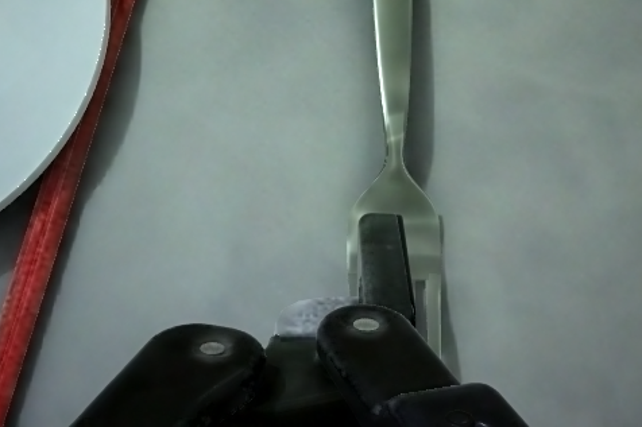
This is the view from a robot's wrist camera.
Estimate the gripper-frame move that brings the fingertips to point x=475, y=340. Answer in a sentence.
From the current fingertip position, point x=475, y=340 is reached by moving 0.001 m left, 0.051 m down and 0.062 m forward.
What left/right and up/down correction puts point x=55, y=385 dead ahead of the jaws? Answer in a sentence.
For the TCP to aim directly at point x=55, y=385, the required in-plane correction is 0.103 m left and 0.059 m down.
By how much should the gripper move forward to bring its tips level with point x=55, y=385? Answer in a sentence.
Along where the gripper points, the separation between its tips and point x=55, y=385 is 0.052 m.
